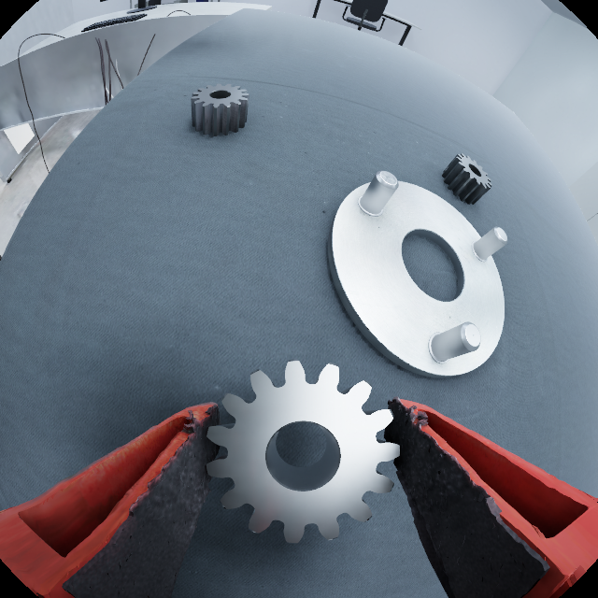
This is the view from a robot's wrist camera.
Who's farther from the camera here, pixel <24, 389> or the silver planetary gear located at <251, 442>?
pixel <24, 389>
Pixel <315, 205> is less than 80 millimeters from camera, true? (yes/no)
no
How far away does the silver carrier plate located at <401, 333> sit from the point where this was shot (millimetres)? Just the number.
130
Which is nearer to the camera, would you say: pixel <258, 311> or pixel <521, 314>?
pixel <258, 311>
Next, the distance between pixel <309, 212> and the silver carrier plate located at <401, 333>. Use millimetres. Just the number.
86
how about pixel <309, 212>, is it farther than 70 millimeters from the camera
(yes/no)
yes
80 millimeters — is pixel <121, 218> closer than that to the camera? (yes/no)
no
